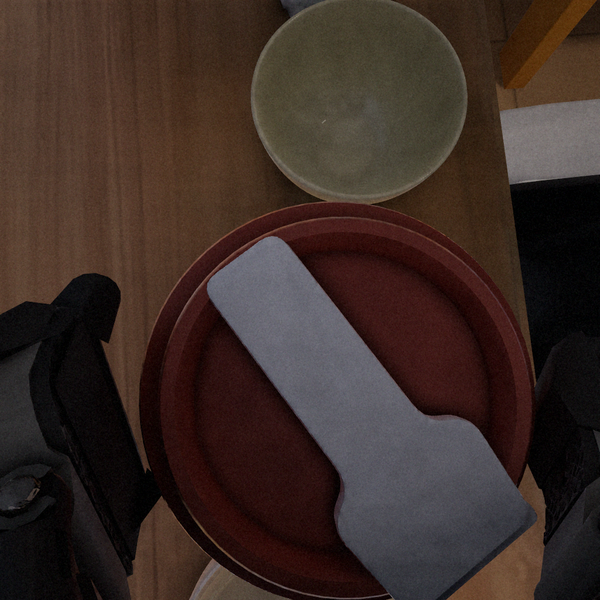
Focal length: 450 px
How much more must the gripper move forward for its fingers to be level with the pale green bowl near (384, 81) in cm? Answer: roughly 21.9 centimetres
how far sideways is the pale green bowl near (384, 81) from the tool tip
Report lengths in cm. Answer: 4.4 centimetres right
